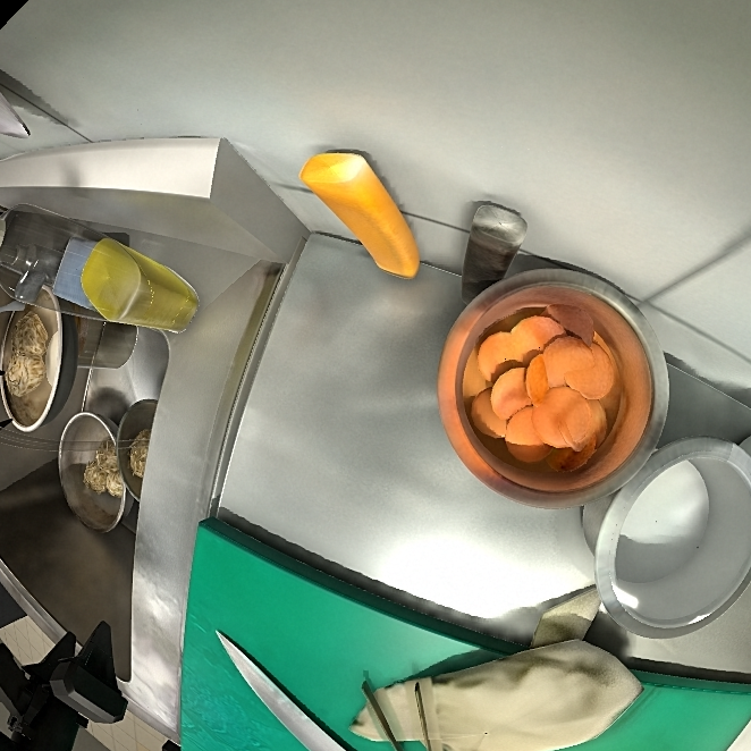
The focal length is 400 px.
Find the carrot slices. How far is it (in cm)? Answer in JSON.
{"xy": [565, 407], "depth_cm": 21.5}
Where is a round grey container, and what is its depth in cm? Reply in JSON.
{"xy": [720, 490], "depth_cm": 18.7}
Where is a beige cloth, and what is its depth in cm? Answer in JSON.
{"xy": [541, 705], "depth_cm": 24.2}
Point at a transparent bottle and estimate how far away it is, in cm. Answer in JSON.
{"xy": [48, 252], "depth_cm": 13.9}
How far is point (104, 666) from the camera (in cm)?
22.4
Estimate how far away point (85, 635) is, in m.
0.37
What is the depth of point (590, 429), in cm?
21.9
